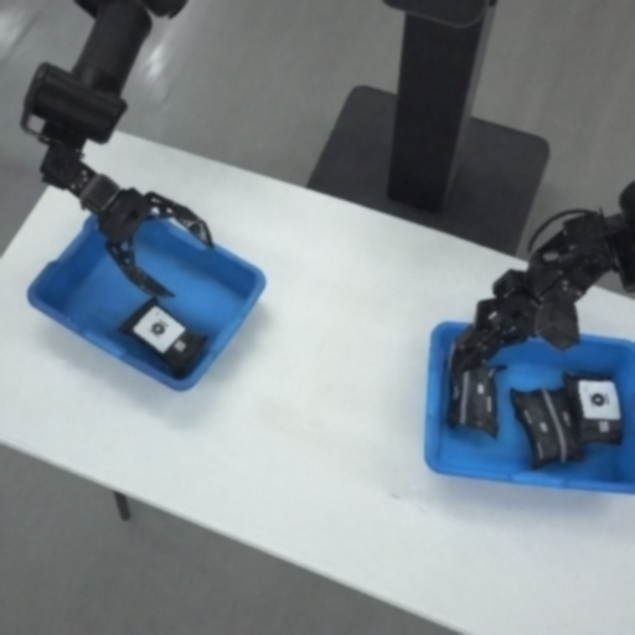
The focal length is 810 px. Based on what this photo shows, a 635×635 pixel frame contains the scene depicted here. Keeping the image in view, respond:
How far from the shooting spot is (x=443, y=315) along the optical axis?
1.343 m

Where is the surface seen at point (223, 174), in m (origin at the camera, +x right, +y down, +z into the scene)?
(-0.169, -0.259, 1.470)

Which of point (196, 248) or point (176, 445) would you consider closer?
point (176, 445)

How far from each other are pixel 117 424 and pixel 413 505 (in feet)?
1.547

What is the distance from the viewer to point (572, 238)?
39.94 inches

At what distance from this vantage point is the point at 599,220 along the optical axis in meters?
1.024

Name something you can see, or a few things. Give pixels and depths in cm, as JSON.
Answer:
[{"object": "black packet", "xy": [478, 411], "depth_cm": 123.4}]

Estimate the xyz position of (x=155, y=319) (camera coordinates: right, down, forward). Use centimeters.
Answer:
(-25.9, 0.3, 130.2)

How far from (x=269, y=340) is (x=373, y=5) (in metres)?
1.743

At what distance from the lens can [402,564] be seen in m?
1.170

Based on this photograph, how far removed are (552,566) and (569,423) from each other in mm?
210

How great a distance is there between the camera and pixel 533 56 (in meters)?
2.576

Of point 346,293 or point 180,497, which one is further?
point 346,293

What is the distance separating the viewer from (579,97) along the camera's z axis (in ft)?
8.206

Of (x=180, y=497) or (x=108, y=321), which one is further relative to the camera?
(x=108, y=321)

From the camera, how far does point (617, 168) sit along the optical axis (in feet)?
7.821

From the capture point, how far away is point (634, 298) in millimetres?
2196

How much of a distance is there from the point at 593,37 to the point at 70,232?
6.311 ft
